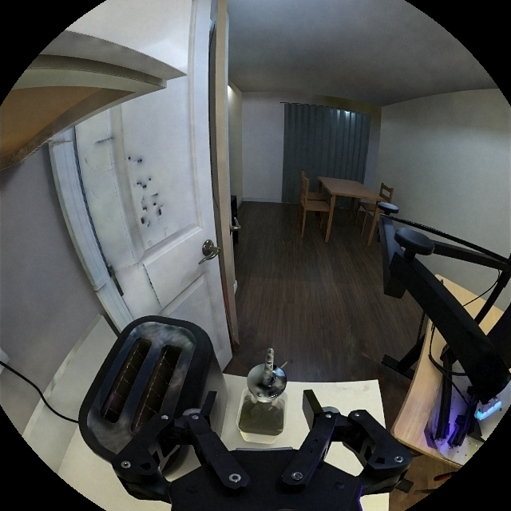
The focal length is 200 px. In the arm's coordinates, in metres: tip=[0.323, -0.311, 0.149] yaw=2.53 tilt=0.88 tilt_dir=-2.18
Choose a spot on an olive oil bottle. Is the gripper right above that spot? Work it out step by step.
Olive oil bottle: pixel (254, 413)
Where the gripper would land: (258, 421)
Gap right in the image ≈ -0.005 m
Gap up in the image ≈ -0.006 m (measured parallel to the ground, though from here the point appears above the landing spot)
Image right, in the arm's axes = (cos(yaw), sin(yaw)) = (cos(2.53), sin(2.53)) = (-0.819, 0.574)
Image up, in the arm's axes = (-sin(yaw), cos(yaw)) = (-0.574, -0.819)
Move = gap right × image right + gap up × image up = -0.005 × (-0.819, 0.574) + (-0.006) × (-0.574, -0.819) = (0.008, 0.002) m
New position = tip + move = (0.323, -0.311) + (0.008, 0.002) = (0.331, -0.309) m
Distance to move = √(0.008² + 0.002²) = 0.008 m
Lined up (within 0.02 m)? 0.008 < 0.02, so yes
